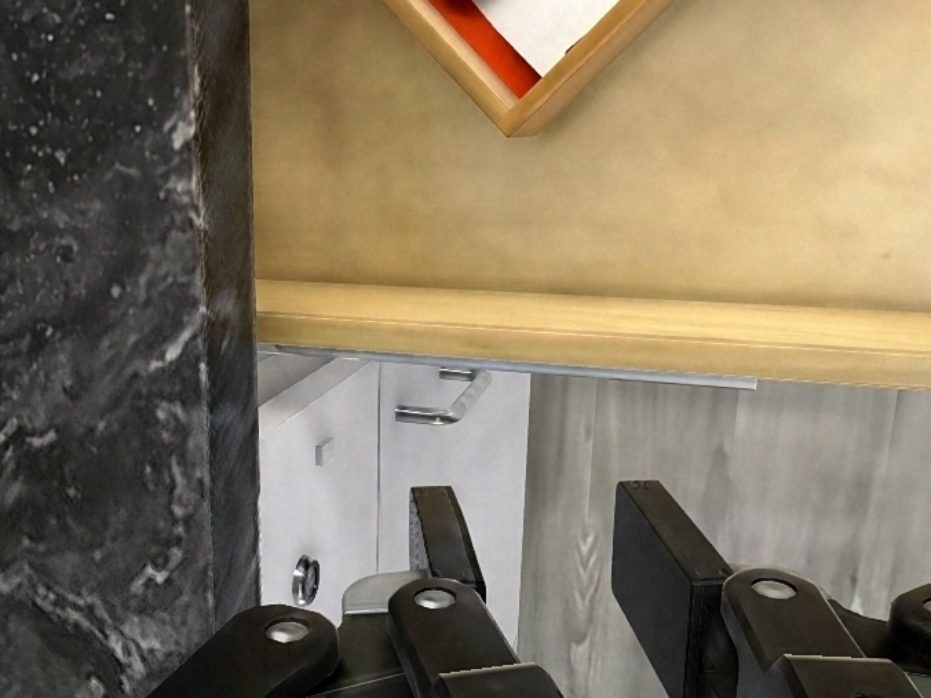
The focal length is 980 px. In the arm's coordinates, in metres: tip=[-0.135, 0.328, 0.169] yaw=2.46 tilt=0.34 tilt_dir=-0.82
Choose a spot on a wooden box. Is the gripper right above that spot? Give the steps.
Wooden box: at (486, 69)
Spot straight below the gripper: (610, 339)
Error right in the picture: about -0.052 m
Error up in the picture: about 0.091 m
Picture right, in the arm's axes = (cos(yaw), sin(yaw)) = (cos(2.46), sin(2.46)) = (-0.777, 0.630)
Picture up, in the arm's axes = (-sin(yaw), cos(yaw)) = (-0.630, -0.777)
Move = error right * picture right + error up * picture up = -0.052 * (-0.777, 0.630) + 0.091 * (-0.630, -0.777) = (-0.017, -0.103) m
New position = tip + move = (-0.135, 0.328) + (-0.017, -0.103) = (-0.152, 0.225) m
Length of the move = sqrt((-0.017)^2 + (-0.103)^2) = 0.104 m
Lined up (within 0.02 m)? 0.104 >= 0.02, so no
